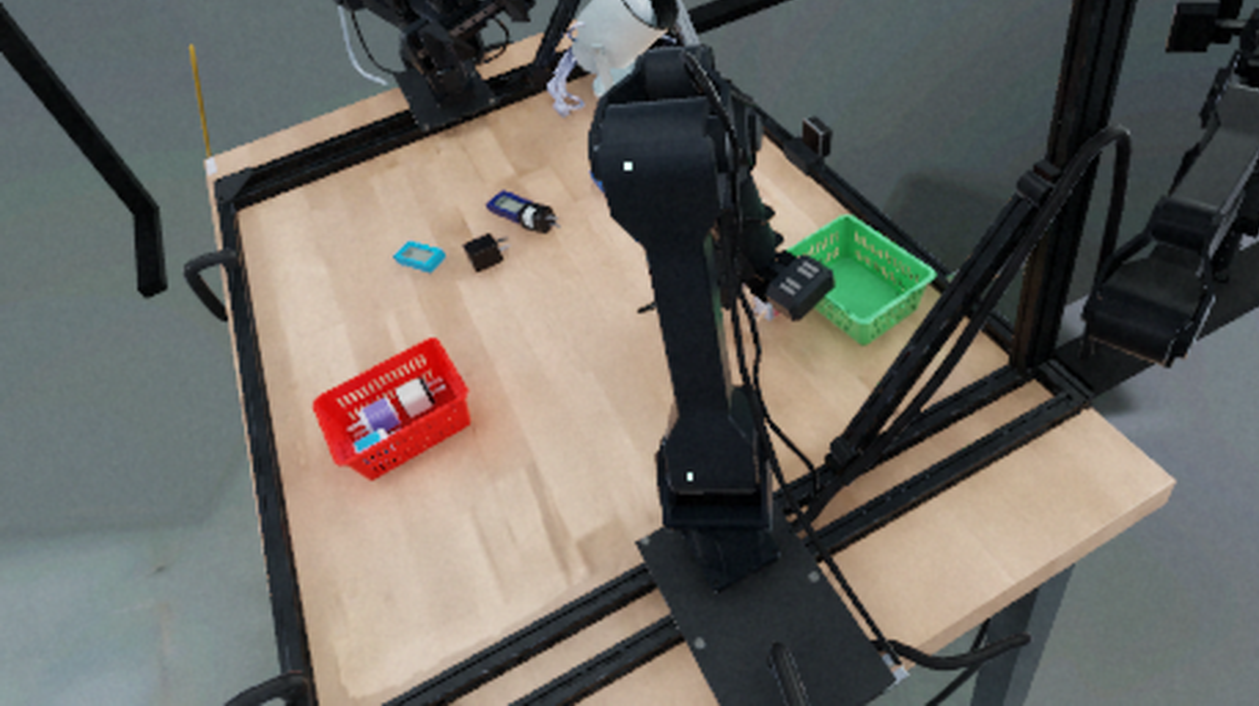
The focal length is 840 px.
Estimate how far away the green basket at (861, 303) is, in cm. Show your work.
True size ≈ 14.8 cm
Edges: (799, 241), (909, 315)
Apparent size = √((909 - 799)² + (315 - 241)²) = 133 px
Distance = focal length × true size / apparent size = 840 × 14.8 / 133 = 93.5 cm
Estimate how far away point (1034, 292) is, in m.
0.738
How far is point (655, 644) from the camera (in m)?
0.685
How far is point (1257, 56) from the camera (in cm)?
76.6
